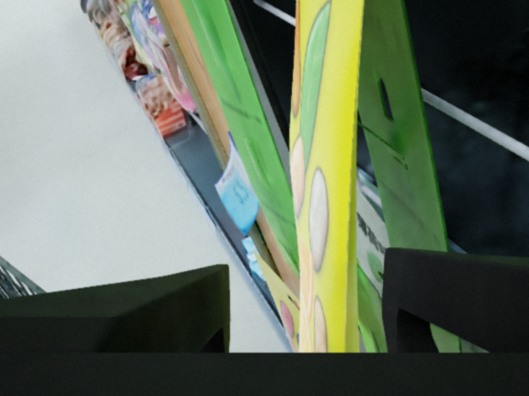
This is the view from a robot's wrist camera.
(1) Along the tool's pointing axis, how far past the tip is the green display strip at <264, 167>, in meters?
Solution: 0.180 meters
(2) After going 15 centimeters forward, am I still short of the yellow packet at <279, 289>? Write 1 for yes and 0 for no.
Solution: 1
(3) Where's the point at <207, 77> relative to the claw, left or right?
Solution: Left
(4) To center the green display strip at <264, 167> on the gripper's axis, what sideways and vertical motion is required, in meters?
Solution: 0.011 meters to the left / 0.027 meters down
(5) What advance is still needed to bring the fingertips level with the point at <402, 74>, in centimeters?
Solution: 4.3 centimeters
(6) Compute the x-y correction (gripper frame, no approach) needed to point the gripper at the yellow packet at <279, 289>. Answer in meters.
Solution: 0.003 meters to the left / 0.115 meters down
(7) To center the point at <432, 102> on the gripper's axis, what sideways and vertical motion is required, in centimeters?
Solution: 3.5 centimeters to the right / 2.7 centimeters up
